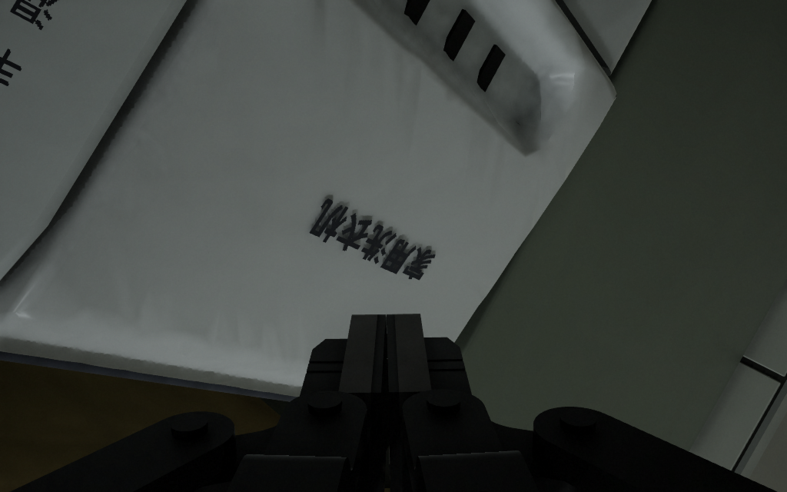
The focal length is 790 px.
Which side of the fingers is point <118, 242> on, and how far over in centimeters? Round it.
Left 5 cm.

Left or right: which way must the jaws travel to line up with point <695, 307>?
Right.

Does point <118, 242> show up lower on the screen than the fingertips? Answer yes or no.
No.

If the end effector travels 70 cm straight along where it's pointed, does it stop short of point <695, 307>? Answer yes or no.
No.

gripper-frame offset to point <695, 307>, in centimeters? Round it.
Right 19 cm, down 11 cm, forward 33 cm.

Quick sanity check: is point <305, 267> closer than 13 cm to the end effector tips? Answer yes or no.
Yes.

